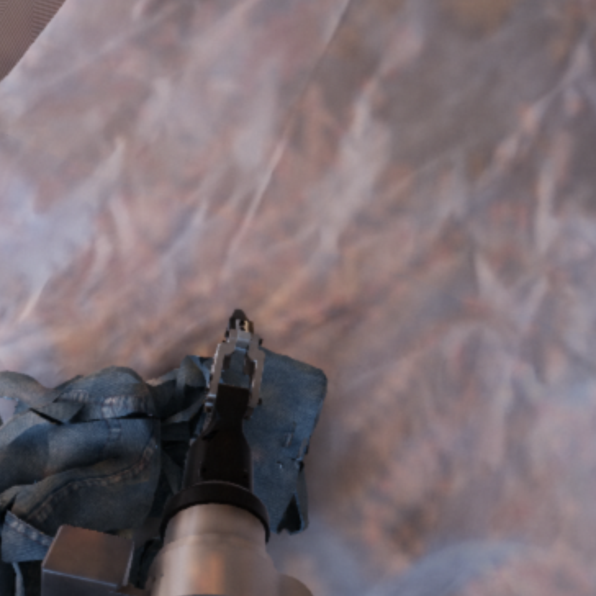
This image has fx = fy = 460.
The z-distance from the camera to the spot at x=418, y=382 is 54.2cm.
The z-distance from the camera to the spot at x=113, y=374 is 37.7cm.
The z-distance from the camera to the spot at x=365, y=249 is 59.6cm.
